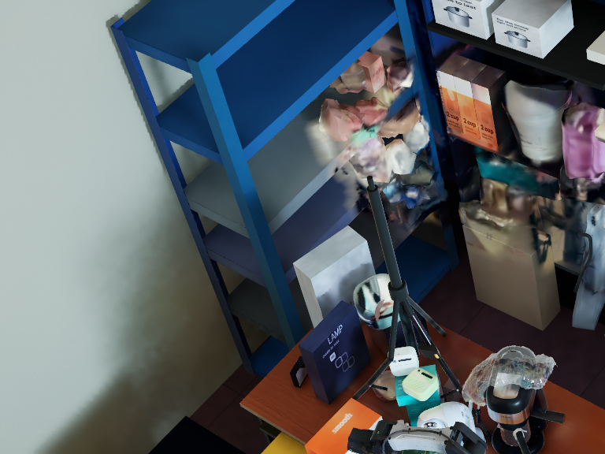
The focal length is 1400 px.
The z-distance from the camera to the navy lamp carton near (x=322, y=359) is 431 cm.
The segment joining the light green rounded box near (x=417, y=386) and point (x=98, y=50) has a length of 159 cm.
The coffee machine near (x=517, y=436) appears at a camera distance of 406 cm.
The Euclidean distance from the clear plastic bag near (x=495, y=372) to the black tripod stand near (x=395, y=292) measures 36 cm.
